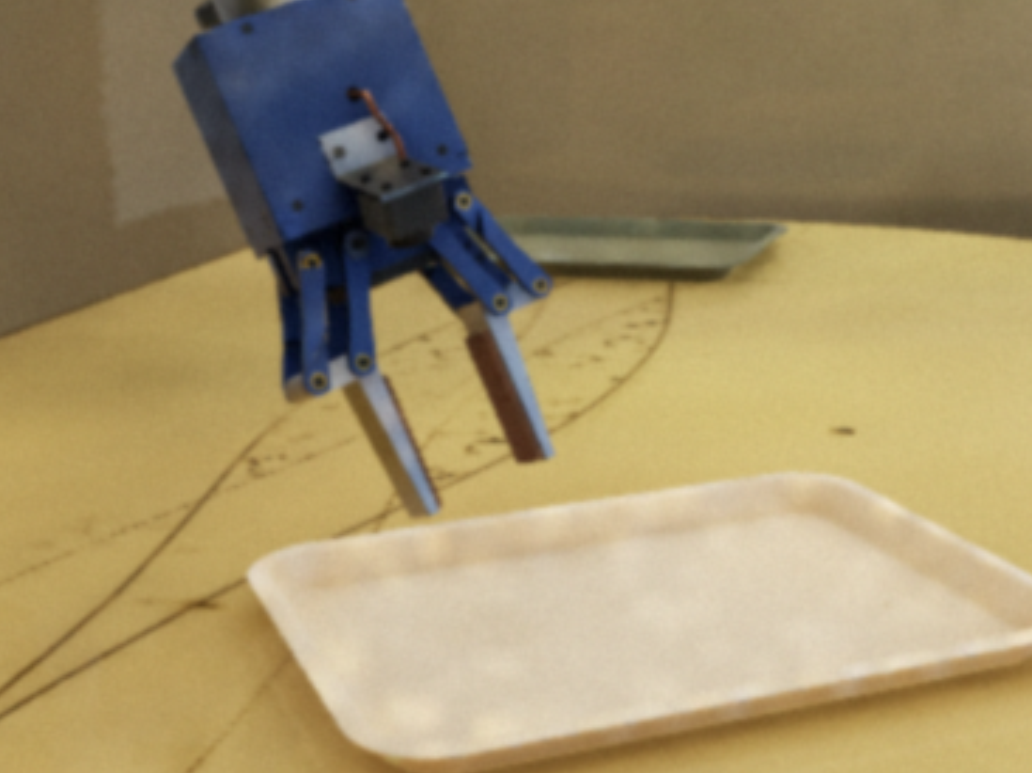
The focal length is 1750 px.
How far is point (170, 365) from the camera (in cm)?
123.3
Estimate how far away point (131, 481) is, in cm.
96.6
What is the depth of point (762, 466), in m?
0.95
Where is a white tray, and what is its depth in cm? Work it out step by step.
Location: (717, 644)
Opposite edges: (304, 670), (1014, 564)
Apparent size = sqrt((1014 - 304)^2 + (670 - 564)^2) = 718 px
Physical size: about 30.4 cm
Depth = focal length * physical size / apparent size = 1750 * 30.4 / 718 = 74.1 cm
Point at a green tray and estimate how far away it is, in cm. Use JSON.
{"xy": [568, 246], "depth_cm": 164.4}
